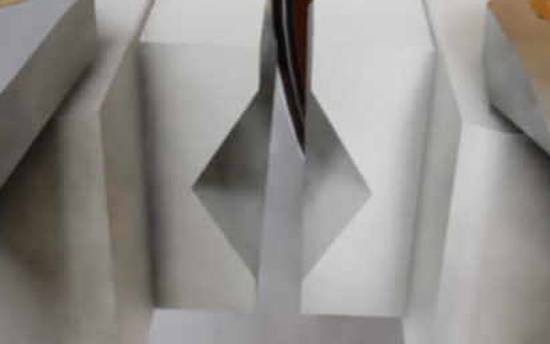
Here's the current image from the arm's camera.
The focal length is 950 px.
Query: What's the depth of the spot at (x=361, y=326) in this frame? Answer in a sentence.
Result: The spot at (x=361, y=326) lies at roughly 0.190 m from the camera.
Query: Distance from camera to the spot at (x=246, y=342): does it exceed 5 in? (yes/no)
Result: yes
